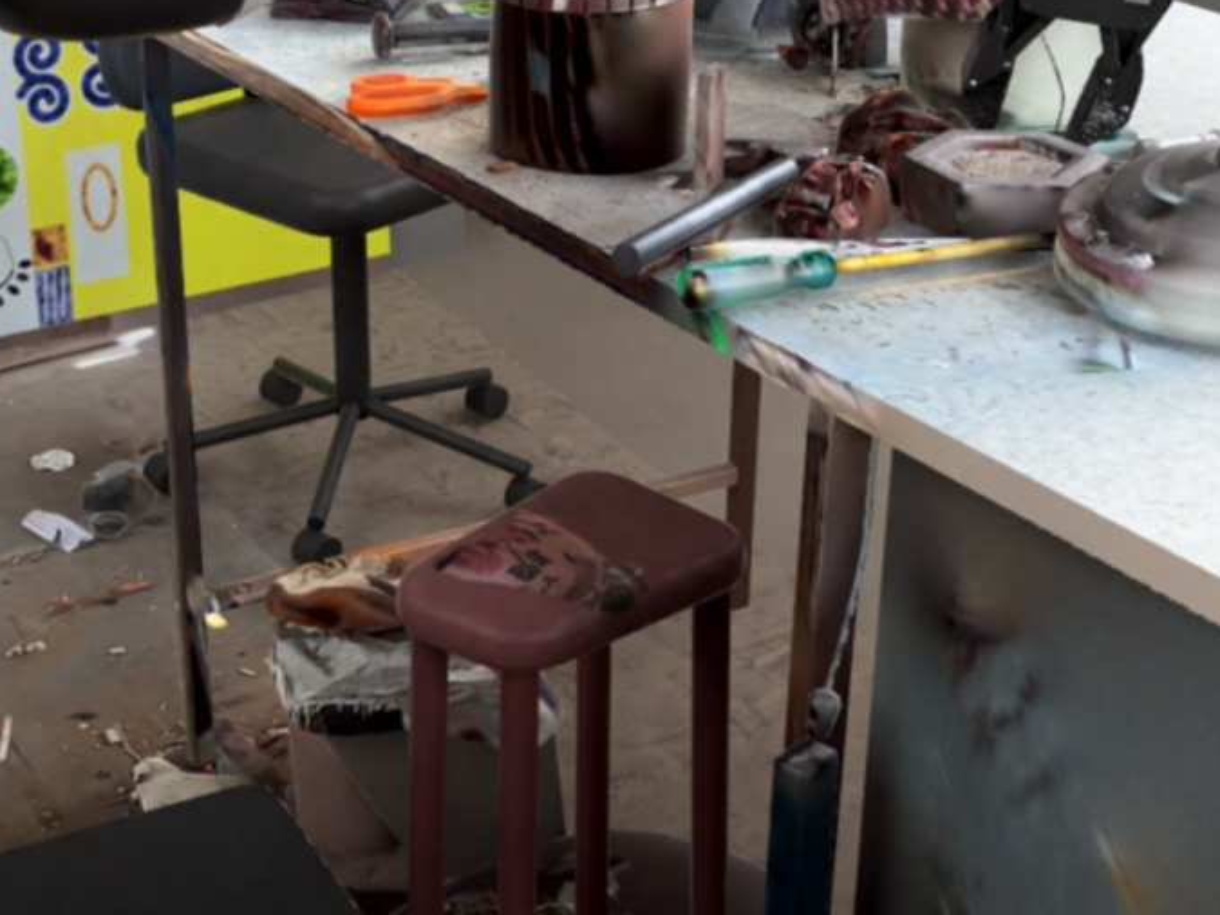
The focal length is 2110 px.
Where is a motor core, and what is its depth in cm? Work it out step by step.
Location: (575, 84)
Opposite edges: (488, 81), (690, 81)
Size in pixels = 690 - 488 = 202 px
Physical size ≈ 13.3 cm
Distance = focal length * physical size / size in pixels = 2110 * 13.3 / 202 = 138.9 cm
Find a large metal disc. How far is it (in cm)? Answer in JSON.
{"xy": [1130, 239], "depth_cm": 111.8}
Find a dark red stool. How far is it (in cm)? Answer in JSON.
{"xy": [604, 554], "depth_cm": 148.6}
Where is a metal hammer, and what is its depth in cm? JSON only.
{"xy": [647, 248], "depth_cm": 118.7}
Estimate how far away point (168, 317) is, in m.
2.016
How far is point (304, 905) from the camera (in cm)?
155.1
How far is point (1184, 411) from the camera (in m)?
1.033
